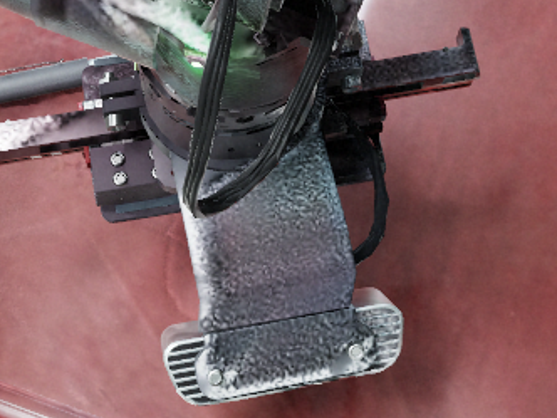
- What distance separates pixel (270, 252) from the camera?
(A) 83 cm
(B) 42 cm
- B
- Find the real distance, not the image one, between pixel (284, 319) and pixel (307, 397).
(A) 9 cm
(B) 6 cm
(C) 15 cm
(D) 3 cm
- A
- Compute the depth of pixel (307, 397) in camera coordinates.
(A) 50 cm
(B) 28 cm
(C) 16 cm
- A
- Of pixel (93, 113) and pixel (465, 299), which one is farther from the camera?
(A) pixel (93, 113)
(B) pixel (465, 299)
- B
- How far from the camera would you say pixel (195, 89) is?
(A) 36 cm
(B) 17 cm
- A
